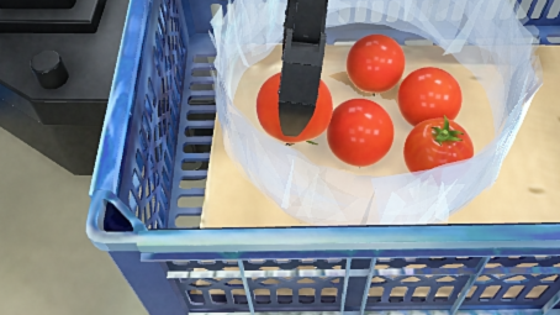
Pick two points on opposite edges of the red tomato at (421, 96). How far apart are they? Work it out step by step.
True size ~ 5.8 cm
Edge pixels: (397, 100), (461, 90)
Apparent size = sqrt((461 - 397)**2 + (100 - 90)**2) = 65 px
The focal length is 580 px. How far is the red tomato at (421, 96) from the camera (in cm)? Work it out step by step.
Distance = focal length * true size / apparent size = 580 * 5.8 / 65 = 51.8 cm
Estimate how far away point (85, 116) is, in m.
1.04
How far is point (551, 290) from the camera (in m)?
0.44
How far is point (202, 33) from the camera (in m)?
0.66
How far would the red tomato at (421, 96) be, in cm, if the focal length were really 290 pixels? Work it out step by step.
Distance = focal length * true size / apparent size = 290 * 5.8 / 65 = 25.9 cm
